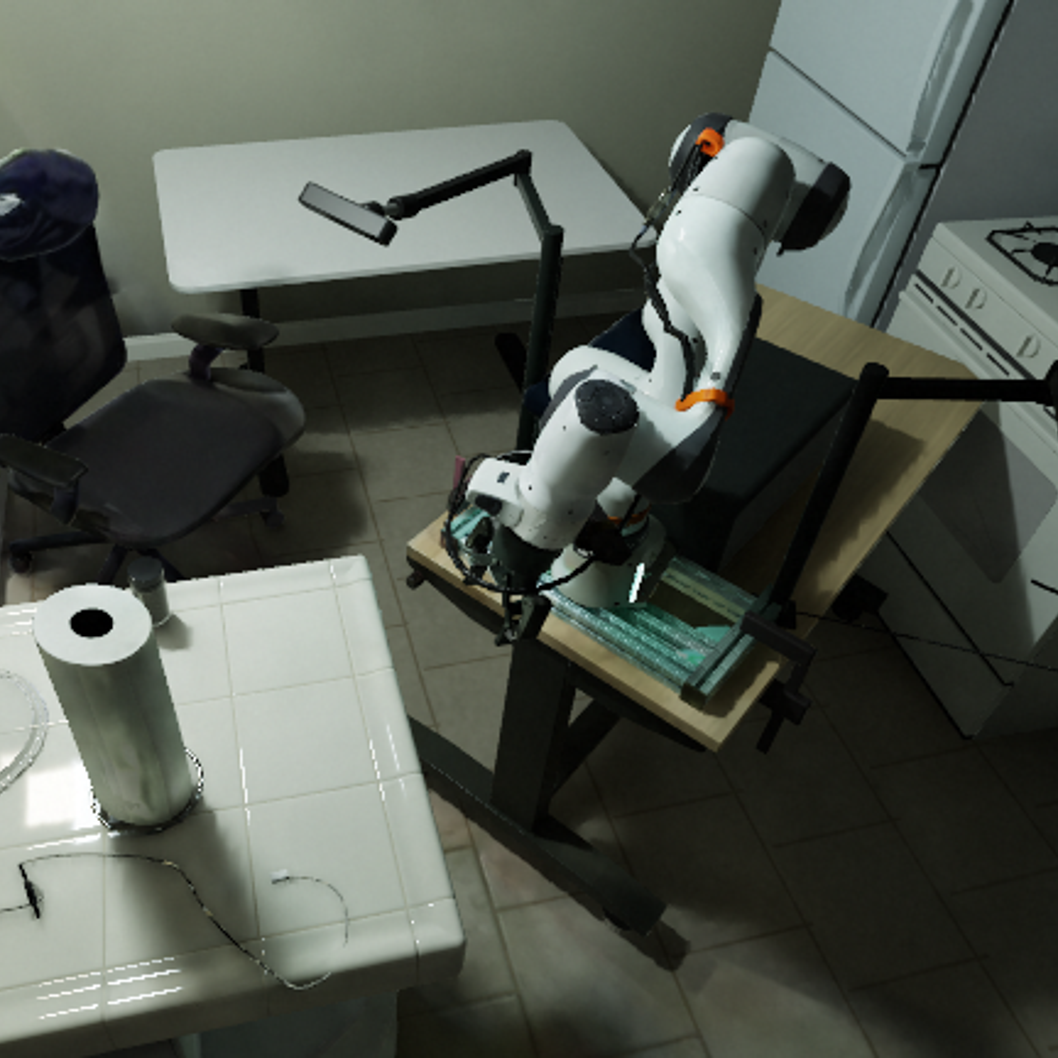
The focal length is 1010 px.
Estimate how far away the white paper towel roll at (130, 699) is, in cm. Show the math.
Physical size: about 10.7 cm
Endpoints: (66, 721), (168, 687)
Apparent size = sqrt((168 - 66)^2 + (721 - 687)^2) = 108 px
Distance = focal length * physical size / apparent size = 1010 * 10.7 / 108 = 100.1 cm
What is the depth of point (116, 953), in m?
1.009
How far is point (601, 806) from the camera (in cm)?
217.7
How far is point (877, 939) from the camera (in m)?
1.982
